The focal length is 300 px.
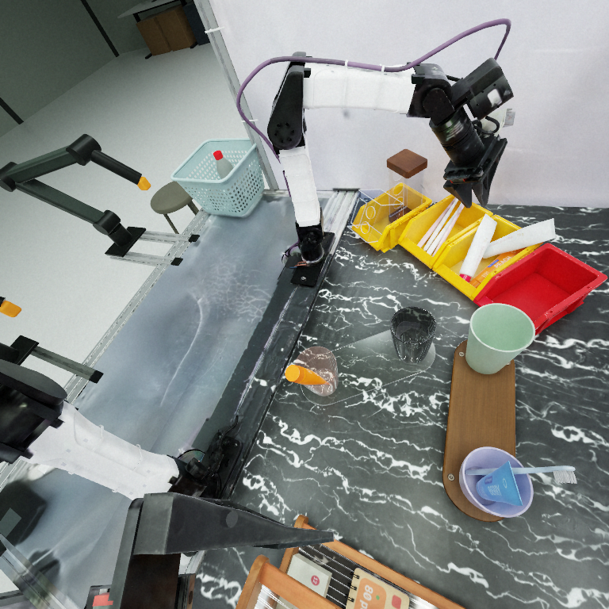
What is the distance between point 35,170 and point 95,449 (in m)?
0.956

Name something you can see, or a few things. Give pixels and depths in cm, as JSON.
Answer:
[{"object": "red bin", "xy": [530, 280], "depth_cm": 66.3}, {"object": "yellow-orange bin", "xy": [450, 261], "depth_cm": 71.0}, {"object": "white toothpaste tube", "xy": [486, 231], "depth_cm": 67.4}, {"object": "light blue toothbrush", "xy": [561, 472], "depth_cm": 32.9}, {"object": "basket", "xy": [181, 177], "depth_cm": 106.7}]

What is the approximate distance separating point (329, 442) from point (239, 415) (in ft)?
0.690

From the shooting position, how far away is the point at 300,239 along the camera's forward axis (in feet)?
2.503

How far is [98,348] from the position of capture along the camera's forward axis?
35.31 inches

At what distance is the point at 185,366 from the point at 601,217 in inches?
42.20

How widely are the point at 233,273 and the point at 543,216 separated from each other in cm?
84.3

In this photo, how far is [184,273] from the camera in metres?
0.982

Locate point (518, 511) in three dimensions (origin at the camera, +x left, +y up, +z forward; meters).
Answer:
(-0.261, -0.253, 0.367)

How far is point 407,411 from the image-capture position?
1.905ft

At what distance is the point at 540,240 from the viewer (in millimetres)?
604

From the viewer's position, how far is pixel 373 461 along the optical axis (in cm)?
54.9

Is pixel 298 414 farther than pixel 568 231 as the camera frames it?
No

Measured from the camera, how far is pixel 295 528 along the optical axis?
17.5 centimetres

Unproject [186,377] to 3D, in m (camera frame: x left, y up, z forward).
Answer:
(0.296, -0.184, 0.754)

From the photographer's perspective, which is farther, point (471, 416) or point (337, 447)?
point (337, 447)

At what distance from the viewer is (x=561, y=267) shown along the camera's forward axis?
2.002 ft

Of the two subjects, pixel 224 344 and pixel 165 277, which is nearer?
pixel 224 344
